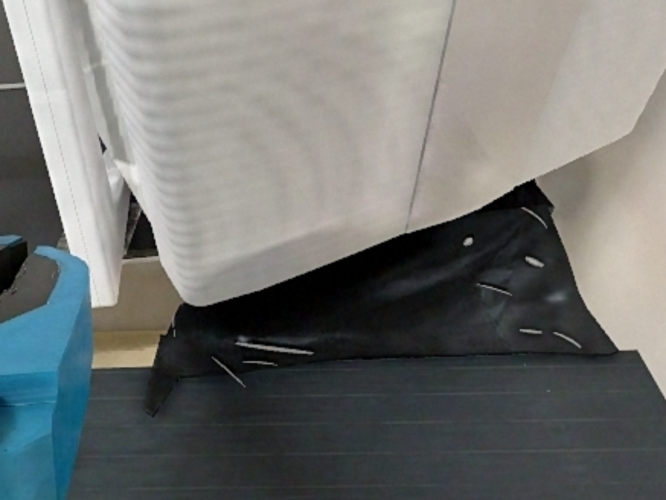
depth from camera for the point at x=340, y=31
I need it in centimeters.
20.4 cm
So which is further, the point at x=81, y=445 or the point at x=390, y=249?
the point at x=390, y=249
Which is the closer of the two, the point at x=194, y=112 or the point at x=570, y=477?
the point at x=194, y=112
